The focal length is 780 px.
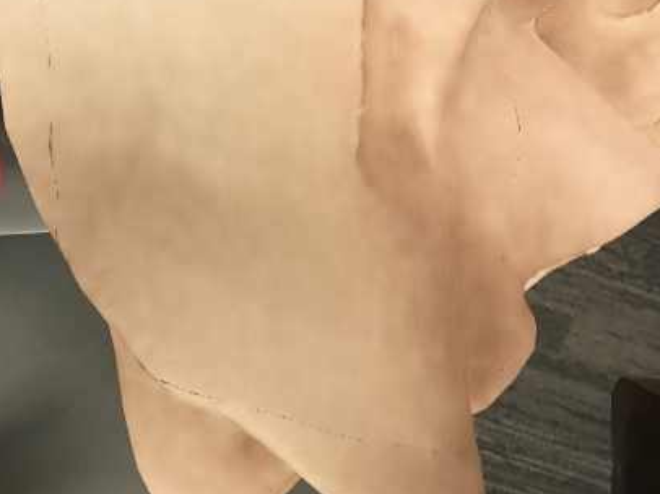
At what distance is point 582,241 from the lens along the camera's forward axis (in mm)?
111

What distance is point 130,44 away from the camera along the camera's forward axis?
8.1 cm

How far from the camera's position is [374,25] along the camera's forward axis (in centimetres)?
8.5

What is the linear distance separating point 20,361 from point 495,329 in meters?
0.682

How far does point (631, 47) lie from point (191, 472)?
0.110 m

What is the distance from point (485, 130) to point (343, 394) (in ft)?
0.124

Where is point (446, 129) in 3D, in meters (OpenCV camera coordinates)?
(0.014, -0.014, 0.093)

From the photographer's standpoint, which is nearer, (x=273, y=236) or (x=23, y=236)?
(x=273, y=236)

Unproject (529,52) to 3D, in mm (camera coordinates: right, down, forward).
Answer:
(29, -28, 113)

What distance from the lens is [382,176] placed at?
0.285ft

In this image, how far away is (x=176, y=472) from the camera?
9.8 centimetres

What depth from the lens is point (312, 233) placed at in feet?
0.272

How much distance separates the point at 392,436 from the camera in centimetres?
8.7

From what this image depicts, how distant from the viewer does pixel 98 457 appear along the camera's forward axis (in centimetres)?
73.3

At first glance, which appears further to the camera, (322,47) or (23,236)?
(23,236)

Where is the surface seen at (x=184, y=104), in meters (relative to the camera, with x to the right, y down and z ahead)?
(-0.015, -0.015, 0.080)

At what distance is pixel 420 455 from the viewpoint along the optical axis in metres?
0.088

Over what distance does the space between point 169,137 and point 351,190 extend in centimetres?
2.0

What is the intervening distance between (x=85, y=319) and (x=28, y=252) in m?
0.080
